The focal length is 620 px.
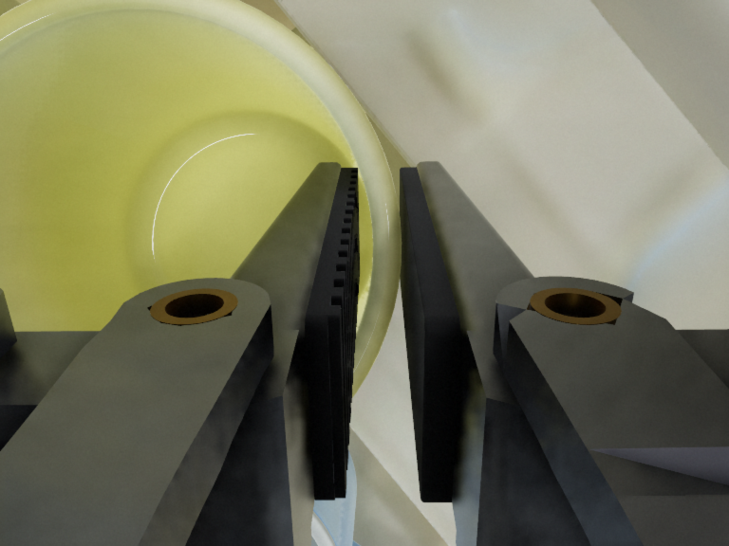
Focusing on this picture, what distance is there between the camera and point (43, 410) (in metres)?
0.032

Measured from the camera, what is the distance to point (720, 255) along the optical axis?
161mm

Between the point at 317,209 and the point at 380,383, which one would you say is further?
the point at 380,383

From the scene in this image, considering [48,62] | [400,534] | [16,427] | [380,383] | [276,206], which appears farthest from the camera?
[400,534]

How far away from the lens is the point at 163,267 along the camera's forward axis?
18.4 centimetres

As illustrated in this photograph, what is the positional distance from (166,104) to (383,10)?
6.0 cm

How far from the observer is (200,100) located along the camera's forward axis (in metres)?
0.154

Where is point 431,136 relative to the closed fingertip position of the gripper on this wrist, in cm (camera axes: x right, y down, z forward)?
(1.5, -2.7, 4.8)

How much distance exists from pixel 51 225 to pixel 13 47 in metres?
0.051

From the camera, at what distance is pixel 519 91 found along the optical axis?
0.161m

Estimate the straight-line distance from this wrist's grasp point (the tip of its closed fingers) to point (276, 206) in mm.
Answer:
74

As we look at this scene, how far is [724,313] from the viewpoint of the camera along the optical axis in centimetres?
16.1

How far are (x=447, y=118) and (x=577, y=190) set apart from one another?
0.039 meters

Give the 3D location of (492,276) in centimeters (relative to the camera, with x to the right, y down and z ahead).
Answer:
(1.2, 0.0, 6.0)

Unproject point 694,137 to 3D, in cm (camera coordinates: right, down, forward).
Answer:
(8.5, -3.5, 16.0)

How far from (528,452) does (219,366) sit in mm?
21

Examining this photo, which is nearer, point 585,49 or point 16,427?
point 16,427

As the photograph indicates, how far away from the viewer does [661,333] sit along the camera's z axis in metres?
0.039

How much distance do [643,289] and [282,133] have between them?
0.108 m

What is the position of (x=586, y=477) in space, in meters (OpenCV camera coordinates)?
(0.010, 0.009, 0.028)

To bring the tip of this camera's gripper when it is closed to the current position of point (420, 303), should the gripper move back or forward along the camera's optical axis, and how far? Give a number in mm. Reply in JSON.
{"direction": "back", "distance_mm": 54}

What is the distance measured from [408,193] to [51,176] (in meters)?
0.083

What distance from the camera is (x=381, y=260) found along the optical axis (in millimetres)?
93

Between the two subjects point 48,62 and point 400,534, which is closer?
point 48,62

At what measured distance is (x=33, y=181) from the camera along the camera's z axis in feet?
0.411

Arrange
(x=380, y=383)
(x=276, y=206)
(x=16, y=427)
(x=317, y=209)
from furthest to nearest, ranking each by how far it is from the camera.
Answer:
(x=380, y=383), (x=276, y=206), (x=317, y=209), (x=16, y=427)

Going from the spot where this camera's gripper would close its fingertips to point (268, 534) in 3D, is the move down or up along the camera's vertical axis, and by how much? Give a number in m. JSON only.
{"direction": "down", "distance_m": 0.028}
